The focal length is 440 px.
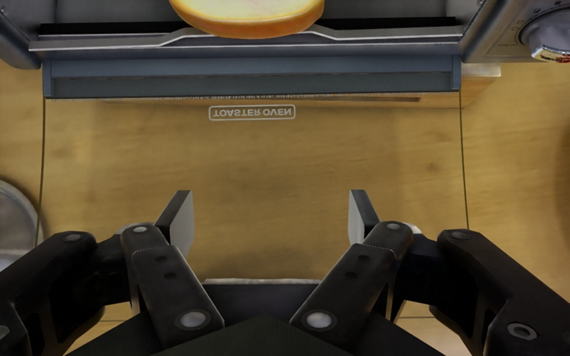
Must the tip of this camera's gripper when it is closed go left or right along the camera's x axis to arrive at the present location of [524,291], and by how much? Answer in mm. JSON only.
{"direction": "right", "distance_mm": 60}

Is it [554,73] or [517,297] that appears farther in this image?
[554,73]

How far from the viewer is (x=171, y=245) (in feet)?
0.383

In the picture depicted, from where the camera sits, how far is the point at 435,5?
12.14 inches

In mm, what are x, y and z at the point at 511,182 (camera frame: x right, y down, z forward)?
(184, 4, 358)

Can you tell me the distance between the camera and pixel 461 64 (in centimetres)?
30.8

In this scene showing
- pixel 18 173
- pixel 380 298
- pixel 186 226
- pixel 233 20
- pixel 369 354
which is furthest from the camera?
pixel 18 173

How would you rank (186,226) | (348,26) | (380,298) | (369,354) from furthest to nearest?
1. (348,26)
2. (186,226)
3. (380,298)
4. (369,354)

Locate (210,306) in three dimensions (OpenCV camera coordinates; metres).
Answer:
(-0.015, 0.026, 0.090)

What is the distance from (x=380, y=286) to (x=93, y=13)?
0.296m

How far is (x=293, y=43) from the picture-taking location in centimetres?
28.6

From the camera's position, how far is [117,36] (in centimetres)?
28.8

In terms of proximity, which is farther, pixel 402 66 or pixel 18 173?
pixel 18 173

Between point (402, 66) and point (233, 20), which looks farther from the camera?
point (402, 66)

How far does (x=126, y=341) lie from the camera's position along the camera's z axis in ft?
0.300

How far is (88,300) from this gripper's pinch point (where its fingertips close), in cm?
8.1

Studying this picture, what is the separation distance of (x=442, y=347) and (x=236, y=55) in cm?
26.2

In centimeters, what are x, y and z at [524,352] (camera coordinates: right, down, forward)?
(4.5, 3.3, 8.3)

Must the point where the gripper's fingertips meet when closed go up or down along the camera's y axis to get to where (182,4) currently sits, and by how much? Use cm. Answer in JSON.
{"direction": "up", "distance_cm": 11.5}

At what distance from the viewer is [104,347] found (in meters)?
0.089

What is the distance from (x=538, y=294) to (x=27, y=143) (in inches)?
15.03

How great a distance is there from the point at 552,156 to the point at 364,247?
0.320 meters

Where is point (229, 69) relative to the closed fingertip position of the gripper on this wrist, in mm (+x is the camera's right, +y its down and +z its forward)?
(-33, -87, 113)

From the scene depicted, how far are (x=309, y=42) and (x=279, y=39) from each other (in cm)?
2.0

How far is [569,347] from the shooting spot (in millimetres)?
83

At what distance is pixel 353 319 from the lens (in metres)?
0.087

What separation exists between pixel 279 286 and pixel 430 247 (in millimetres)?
52
